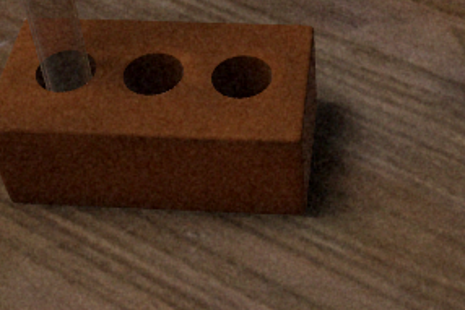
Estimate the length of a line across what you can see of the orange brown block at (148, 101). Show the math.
Physical size ≈ 6.4 cm
Edge pixels: (144, 209), (152, 21)
Apparent size = sqrt((152 - 144)^2 + (209 - 21)^2) = 188 px
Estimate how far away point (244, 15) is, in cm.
38.1
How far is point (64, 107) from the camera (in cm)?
29.6
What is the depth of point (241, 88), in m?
0.32
